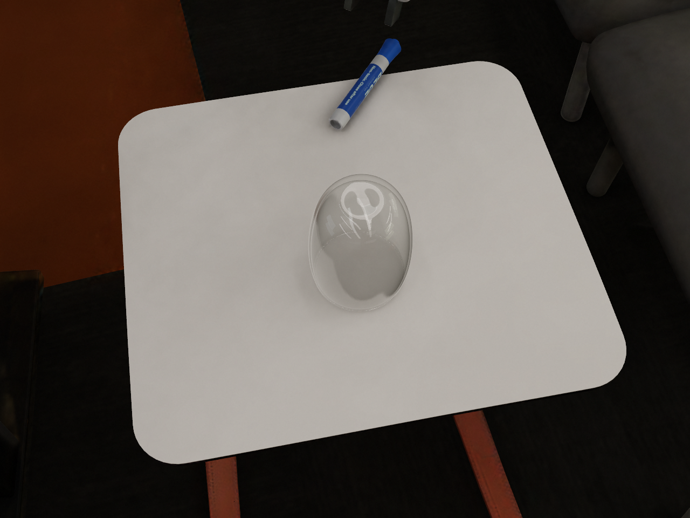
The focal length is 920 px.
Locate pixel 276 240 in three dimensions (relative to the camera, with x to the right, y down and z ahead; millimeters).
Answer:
(-62, -16, 829)

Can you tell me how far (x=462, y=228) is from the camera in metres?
0.837

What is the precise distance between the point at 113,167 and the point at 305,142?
82.7 centimetres

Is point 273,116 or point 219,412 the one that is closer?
point 219,412

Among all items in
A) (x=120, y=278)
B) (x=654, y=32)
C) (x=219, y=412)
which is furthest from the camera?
(x=120, y=278)

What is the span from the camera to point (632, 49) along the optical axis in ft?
3.928

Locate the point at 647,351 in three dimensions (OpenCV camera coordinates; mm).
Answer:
(481, 147, 1461)

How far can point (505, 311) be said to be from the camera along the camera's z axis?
798 mm

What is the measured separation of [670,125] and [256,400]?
0.673m

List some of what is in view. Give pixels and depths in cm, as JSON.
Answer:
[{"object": "clear glass", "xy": [356, 276], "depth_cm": 73.4}, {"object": "blue marker", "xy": [350, 100], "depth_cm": 88.5}]

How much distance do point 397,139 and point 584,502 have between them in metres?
0.725

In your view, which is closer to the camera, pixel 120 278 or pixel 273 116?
pixel 273 116

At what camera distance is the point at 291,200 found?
849mm

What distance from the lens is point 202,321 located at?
0.790 m

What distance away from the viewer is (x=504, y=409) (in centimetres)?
141.3

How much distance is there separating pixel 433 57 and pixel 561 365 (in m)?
1.080

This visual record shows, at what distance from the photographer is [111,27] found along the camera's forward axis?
1773 mm

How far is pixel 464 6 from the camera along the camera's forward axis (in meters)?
1.808
